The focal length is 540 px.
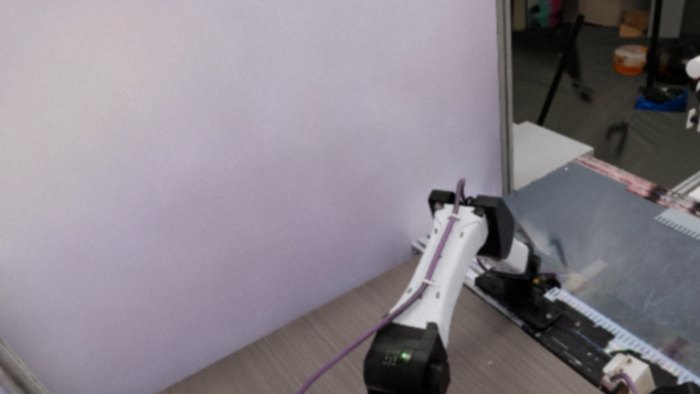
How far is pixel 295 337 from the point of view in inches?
42.80

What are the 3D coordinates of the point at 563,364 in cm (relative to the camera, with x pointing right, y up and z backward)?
(37.6, -29.6, -87.4)

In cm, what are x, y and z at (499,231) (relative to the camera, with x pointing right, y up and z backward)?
(19.4, -4.4, -67.0)

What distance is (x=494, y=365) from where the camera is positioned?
910 mm

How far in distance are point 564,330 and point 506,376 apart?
0.506 feet

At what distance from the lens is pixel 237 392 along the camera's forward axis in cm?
100.0

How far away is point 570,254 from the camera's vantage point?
3.644 ft

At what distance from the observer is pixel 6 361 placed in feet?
2.996

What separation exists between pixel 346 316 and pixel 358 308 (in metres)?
0.030

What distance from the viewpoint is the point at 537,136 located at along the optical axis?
159.9 centimetres

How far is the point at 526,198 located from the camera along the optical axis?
1.328 metres

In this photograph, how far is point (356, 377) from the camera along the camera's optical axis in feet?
3.159

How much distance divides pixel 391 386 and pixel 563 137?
1.247 metres

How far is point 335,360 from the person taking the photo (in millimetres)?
564

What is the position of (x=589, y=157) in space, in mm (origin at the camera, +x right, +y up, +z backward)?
(680, 115, -1446)
